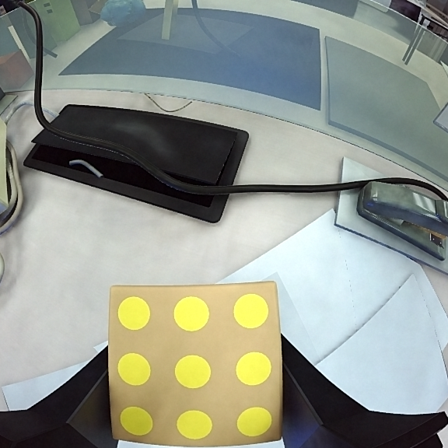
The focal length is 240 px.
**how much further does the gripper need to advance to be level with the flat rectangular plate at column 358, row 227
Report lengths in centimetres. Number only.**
10.8

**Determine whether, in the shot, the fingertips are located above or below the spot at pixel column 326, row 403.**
above

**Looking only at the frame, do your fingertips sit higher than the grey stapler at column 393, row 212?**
no

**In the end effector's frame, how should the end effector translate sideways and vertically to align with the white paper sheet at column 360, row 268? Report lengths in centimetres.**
14.3 to the right, 2.2 down

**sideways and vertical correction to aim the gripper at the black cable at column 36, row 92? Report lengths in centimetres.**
15.3 to the left, 13.4 up

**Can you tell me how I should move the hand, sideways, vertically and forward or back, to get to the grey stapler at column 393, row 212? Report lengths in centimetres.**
17.0 to the right, 3.0 up, 9.0 forward

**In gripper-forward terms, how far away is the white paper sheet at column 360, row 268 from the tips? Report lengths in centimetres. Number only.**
8.4

